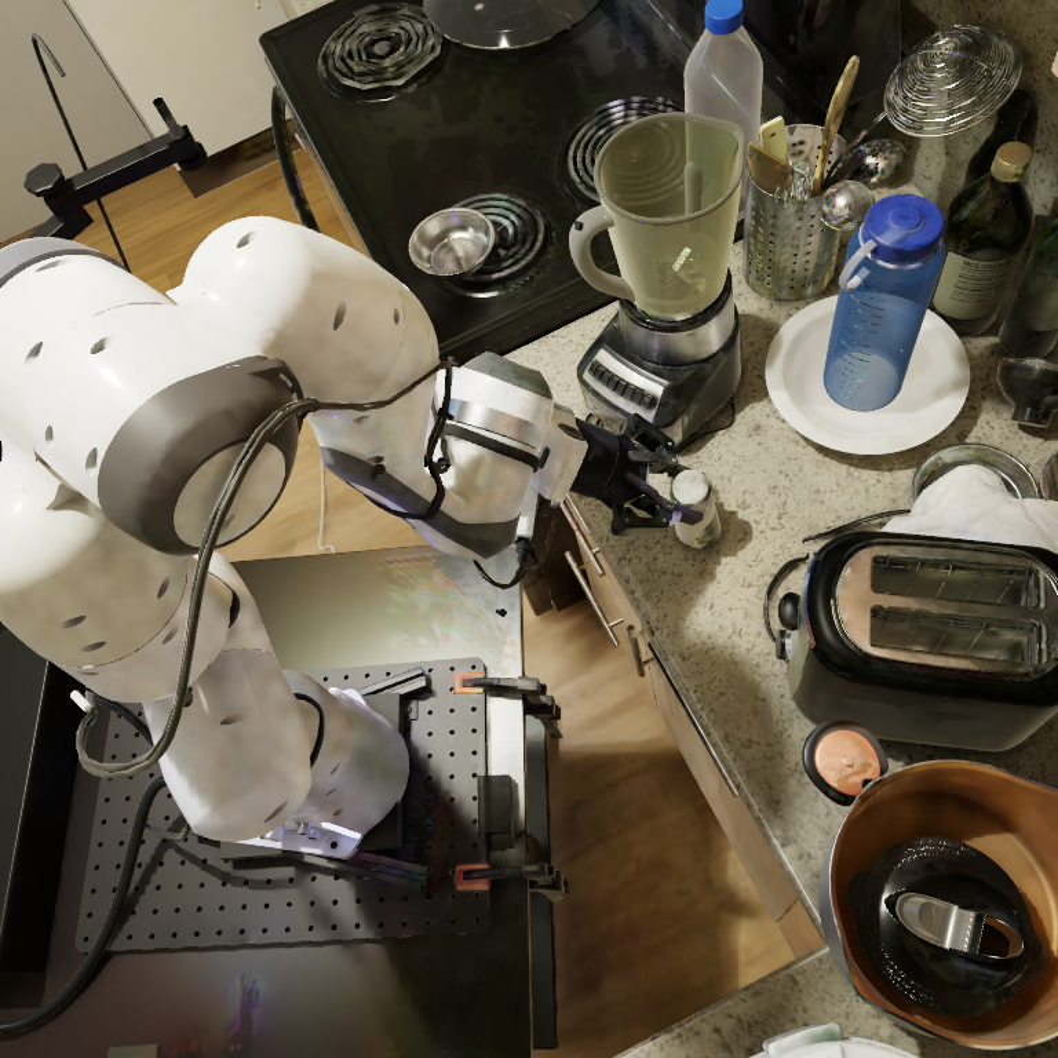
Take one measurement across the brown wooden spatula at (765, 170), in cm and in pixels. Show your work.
Real size ≈ 5.5 cm
Edges: (748, 160), (790, 185)
Size in pixels = √((790 − 748)² + (185 − 160)²) = 49 px
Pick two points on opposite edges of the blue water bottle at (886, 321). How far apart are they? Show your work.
Real size ≈ 9.0 cm
Edges: (836, 307), (919, 330)
Size in pixels = √((919 − 836)² + (330 − 307)²) = 86 px
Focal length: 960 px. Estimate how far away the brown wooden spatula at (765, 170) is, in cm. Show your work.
Distance = focal length × real size ÷ size in pixels = 960 × 5.5 ÷ 49 = 107.8 cm
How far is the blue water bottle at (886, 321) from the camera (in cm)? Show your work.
Distance = focal length × real size ÷ size in pixels = 960 × 9.0 ÷ 86 = 100.5 cm
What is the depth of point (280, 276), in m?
0.534
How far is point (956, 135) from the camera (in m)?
1.161
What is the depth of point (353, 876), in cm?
105.9
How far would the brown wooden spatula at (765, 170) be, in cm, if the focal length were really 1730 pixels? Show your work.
Distance = focal length × real size ÷ size in pixels = 1730 × 5.5 ÷ 49 = 194.2 cm
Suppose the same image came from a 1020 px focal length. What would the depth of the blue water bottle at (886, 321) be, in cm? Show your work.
Distance = focal length × real size ÷ size in pixels = 1020 × 9.0 ÷ 86 = 106.7 cm
